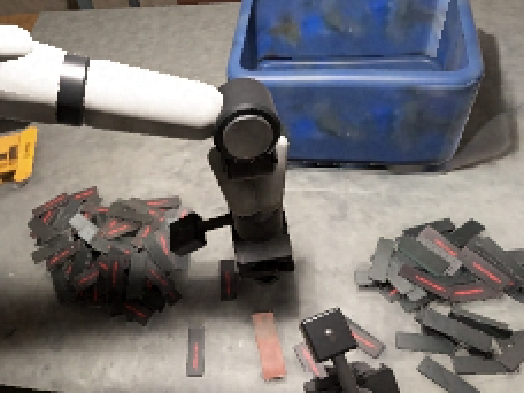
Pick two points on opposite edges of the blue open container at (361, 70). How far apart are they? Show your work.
Physical size ≈ 31.7 cm
Edge pixels: (225, 70), (484, 70)
Size in pixels = 484 − 225 = 259 px
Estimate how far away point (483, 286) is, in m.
0.623
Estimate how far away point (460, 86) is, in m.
0.596
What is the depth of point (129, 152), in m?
0.877
